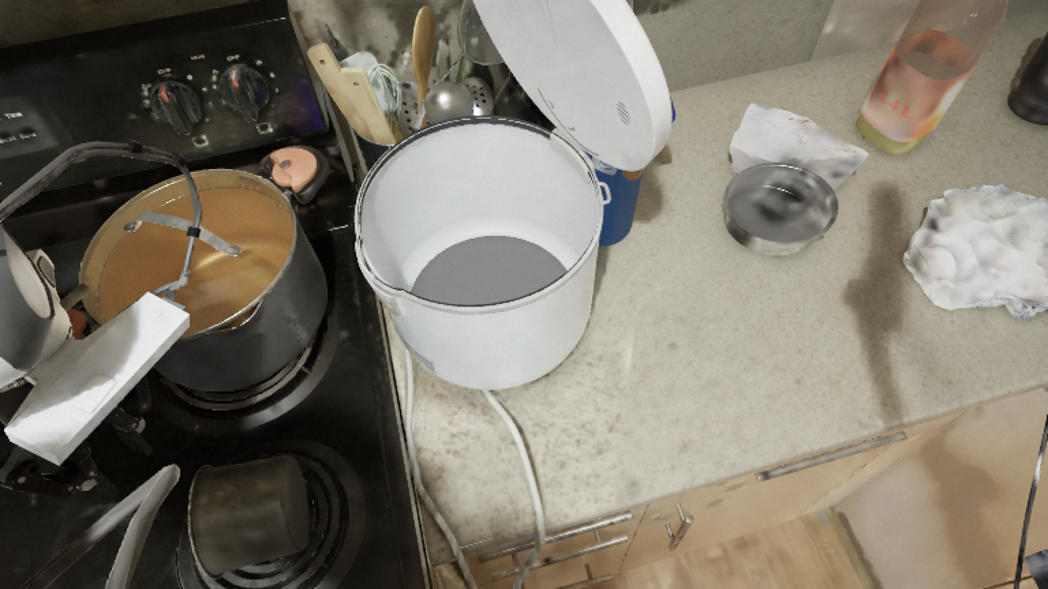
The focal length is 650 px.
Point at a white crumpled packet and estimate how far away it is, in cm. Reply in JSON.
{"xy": [759, 124], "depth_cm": 91.2}
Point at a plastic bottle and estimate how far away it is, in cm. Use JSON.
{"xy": [943, 37], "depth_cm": 81.5}
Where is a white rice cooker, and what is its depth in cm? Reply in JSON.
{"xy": [481, 228], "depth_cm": 91.4}
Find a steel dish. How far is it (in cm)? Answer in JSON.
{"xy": [774, 191], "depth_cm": 94.2}
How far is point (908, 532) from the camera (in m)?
1.197
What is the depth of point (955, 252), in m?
0.846
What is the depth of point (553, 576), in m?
1.222
